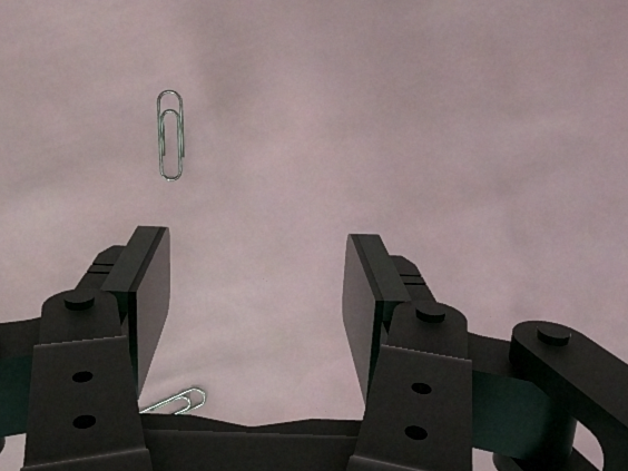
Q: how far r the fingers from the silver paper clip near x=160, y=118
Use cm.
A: 7.2
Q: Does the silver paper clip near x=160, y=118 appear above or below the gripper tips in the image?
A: above
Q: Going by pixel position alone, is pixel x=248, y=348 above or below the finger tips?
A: below
